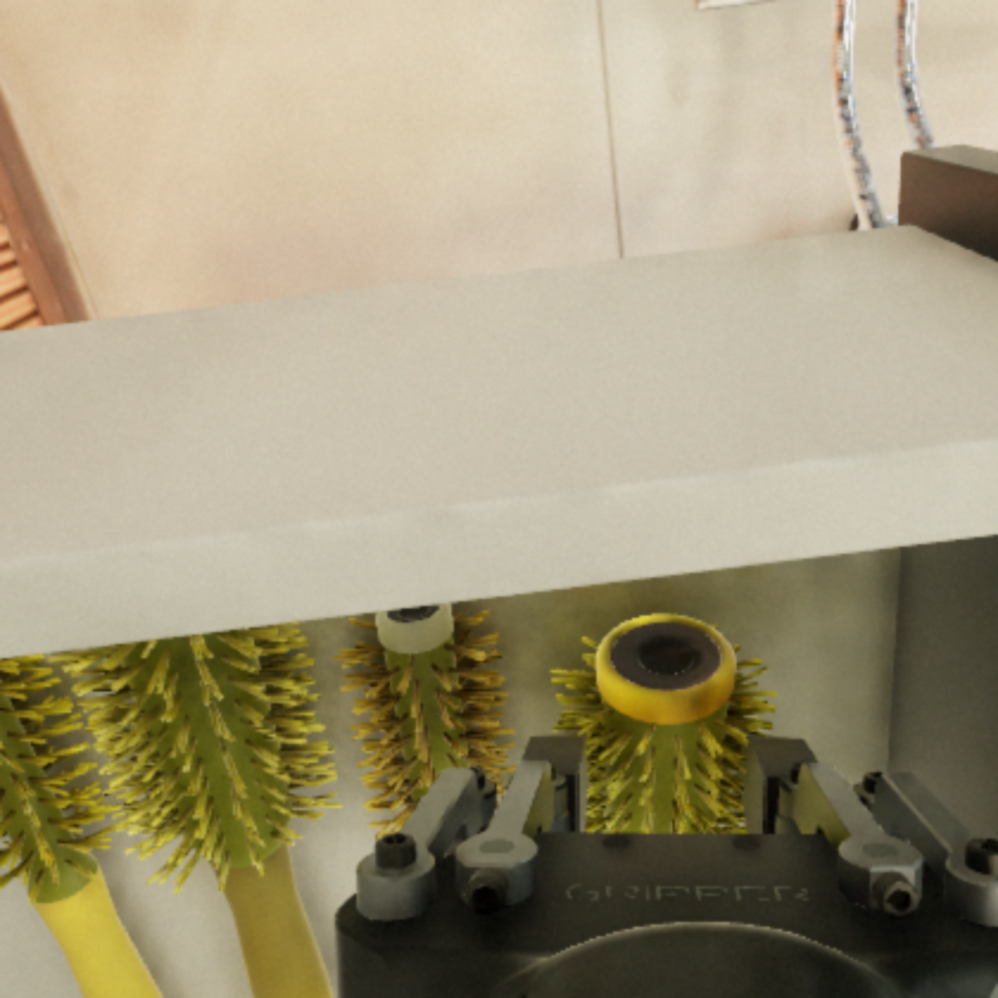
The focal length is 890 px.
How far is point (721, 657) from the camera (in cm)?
20.5
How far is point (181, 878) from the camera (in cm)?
21.4
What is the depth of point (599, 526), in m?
0.095
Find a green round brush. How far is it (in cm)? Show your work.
Pixel: (645, 756)
Endpoints: (558, 724), (771, 724)
Span in pixels = 771 - 558 = 213 px
Actual span ≈ 5.2 cm
Depth = focal length * actual span / span in pixels = 890 * 5.2 / 213 = 21.7 cm
